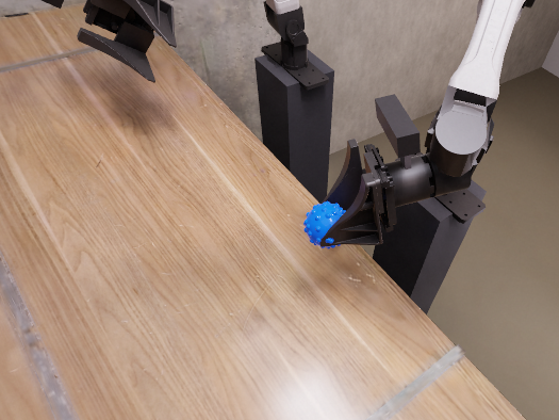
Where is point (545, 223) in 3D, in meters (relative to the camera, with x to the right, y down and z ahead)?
(1.293, 0.057, 1.811)

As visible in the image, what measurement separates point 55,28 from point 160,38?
23.8 cm

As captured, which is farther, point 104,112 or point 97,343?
point 104,112

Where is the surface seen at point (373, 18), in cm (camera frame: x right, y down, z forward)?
(40.5, -79.0, 176.7)

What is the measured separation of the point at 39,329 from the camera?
64.9 cm

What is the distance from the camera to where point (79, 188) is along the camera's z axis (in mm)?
830

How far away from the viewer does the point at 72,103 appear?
992 mm

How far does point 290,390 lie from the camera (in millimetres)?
559

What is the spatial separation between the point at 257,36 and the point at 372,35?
54.8cm

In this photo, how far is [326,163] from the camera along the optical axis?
1291 millimetres

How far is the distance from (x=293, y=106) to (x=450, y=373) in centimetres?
74.3

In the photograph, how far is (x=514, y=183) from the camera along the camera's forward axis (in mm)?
1995

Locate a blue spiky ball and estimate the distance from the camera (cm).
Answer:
(313, 221), 53.9 cm

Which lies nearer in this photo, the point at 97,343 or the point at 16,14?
the point at 97,343

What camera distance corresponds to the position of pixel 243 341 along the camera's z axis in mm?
612

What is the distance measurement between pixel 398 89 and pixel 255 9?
0.92 m

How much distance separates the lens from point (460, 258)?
5.597 ft

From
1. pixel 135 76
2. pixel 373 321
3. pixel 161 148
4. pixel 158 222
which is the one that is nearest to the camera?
pixel 373 321
